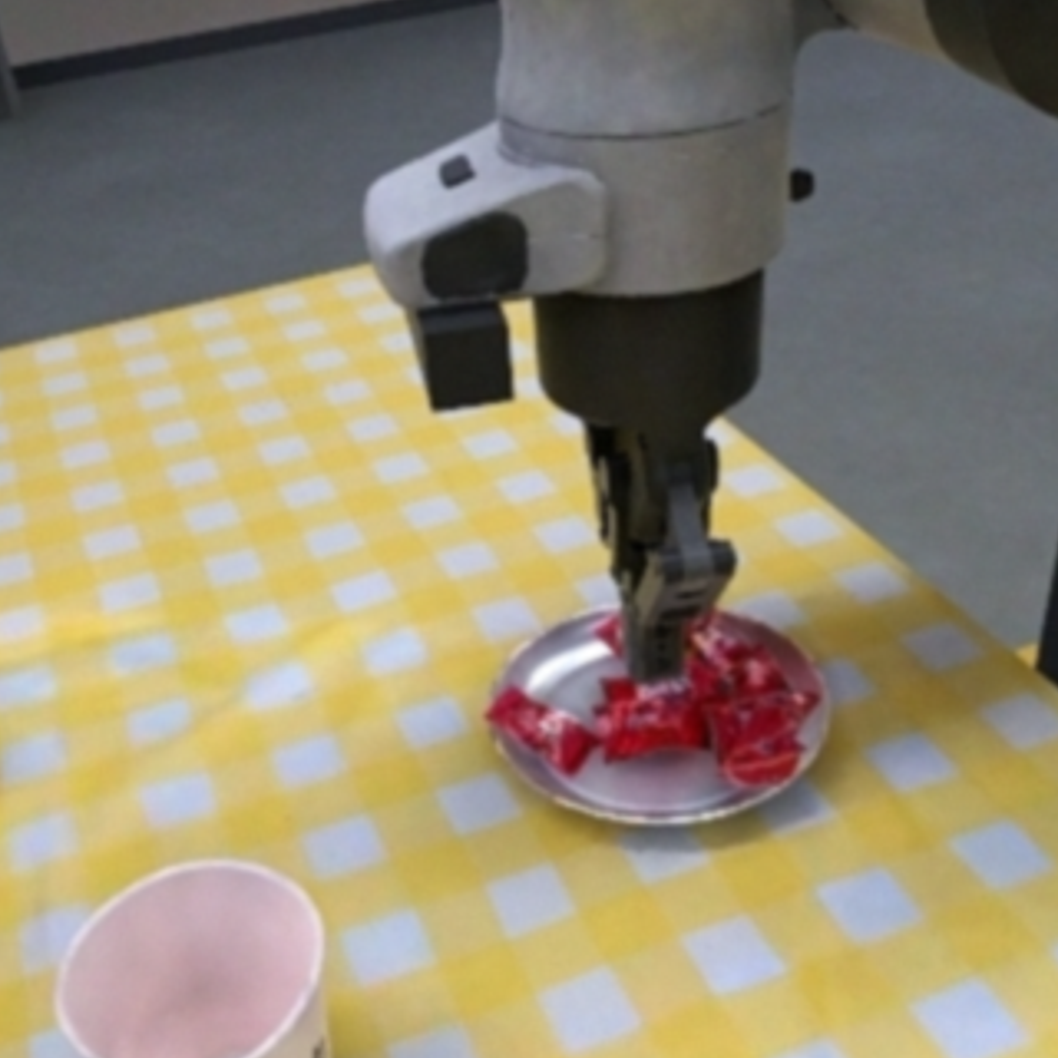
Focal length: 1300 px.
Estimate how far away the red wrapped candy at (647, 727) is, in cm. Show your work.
Physical span ≈ 4.4 cm
Edge pixels: (601, 736), (706, 717)
Apparent span = √((706 - 601)² + (736 - 717)²) = 107 px
Depth = focal length · physical span / apparent span = 1300 · 4.4 / 107 = 53.5 cm
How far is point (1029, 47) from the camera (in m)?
0.303
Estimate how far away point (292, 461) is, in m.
0.758
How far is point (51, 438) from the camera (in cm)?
81.0
